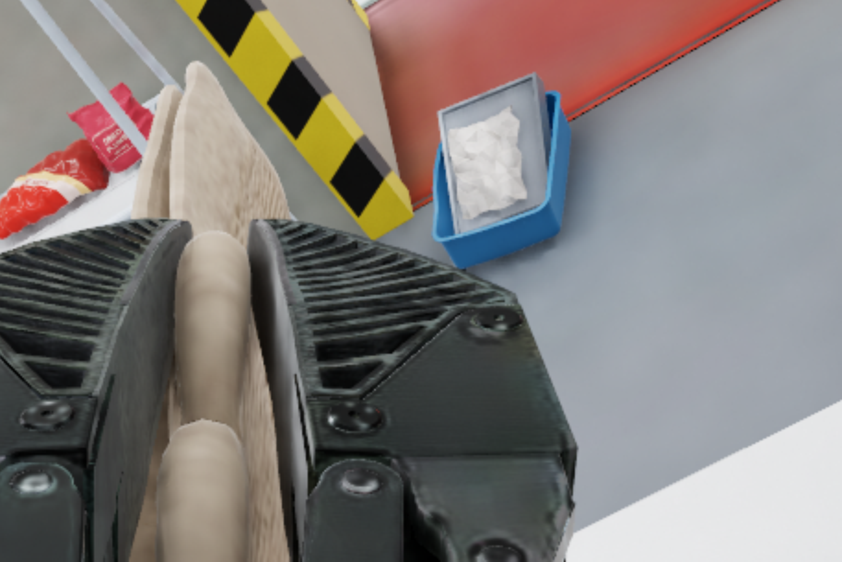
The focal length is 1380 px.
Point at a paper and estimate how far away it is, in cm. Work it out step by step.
Location: (483, 181)
Edge pixels: (453, 168), (521, 157)
Size in pixels = sqrt((521 - 453)^2 + (168 - 157)^2) = 69 px
True size ≈ 10.7 cm
Depth = focal length * true size / size in pixels = 1380 * 10.7 / 69 = 214.0 cm
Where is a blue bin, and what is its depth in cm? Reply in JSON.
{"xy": [505, 244], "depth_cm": 208.8}
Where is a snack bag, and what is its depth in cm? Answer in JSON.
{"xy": [43, 201], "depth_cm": 202.5}
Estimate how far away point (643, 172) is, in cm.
206.2
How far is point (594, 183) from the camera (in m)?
2.12
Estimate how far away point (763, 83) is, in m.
2.04
